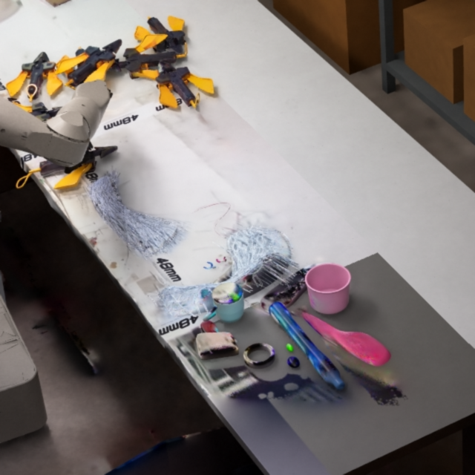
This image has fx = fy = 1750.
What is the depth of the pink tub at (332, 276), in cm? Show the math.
True size ≈ 12.4 cm
Edges: (328, 263), (328, 314)
Size in pixels = 314 − 263 = 51 px
Depth = focal length × true size / size in pixels = 1750 × 12.4 / 51 = 425.5 cm
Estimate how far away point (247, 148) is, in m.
4.70
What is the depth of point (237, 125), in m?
4.79
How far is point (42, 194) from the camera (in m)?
5.85
